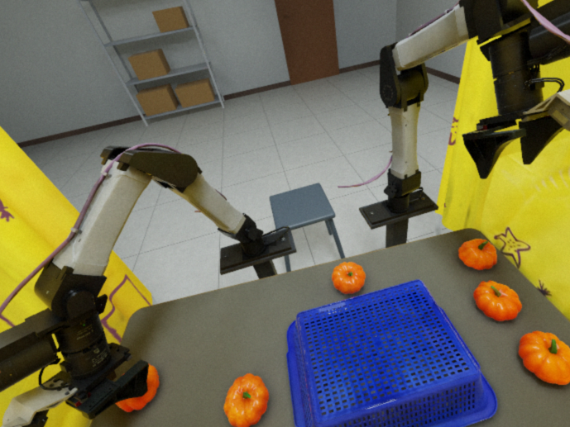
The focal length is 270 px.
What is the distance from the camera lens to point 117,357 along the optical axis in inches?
21.28

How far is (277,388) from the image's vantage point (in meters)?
0.56

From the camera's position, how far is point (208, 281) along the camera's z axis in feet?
5.87

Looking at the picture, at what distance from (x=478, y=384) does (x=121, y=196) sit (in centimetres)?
64.6

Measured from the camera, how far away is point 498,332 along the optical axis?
1.708 feet

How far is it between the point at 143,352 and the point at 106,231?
36.7cm

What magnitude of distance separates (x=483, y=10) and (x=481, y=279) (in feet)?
1.81

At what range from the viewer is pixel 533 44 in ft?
1.02

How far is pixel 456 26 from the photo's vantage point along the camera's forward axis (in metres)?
0.39

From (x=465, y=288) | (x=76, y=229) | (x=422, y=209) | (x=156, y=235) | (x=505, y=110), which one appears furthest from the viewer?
(x=156, y=235)

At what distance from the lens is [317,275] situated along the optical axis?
2.396 ft

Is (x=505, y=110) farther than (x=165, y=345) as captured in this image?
No

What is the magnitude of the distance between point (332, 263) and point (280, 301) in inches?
6.65

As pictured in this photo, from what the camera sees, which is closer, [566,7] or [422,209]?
[566,7]

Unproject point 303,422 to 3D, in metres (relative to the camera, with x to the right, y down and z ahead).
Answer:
(0.036, 0.371, 0.503)

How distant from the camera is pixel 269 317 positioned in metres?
0.68

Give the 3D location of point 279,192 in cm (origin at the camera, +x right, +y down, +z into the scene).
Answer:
(-3.6, -18.6, 234.8)
